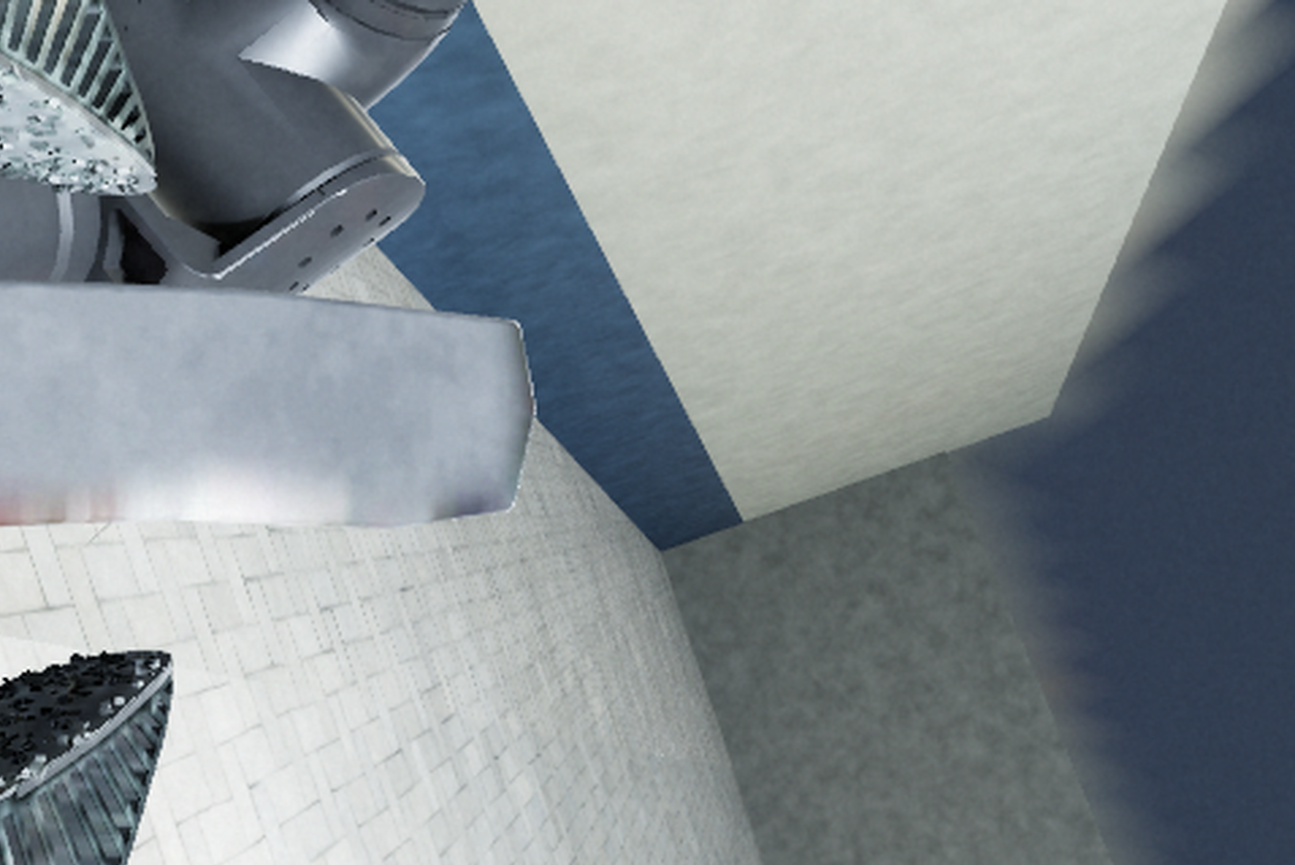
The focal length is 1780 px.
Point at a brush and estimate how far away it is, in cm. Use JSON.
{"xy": [193, 383], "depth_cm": 19.4}
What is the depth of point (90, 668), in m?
0.187
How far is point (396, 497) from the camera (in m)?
0.215
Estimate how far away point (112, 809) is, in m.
0.173
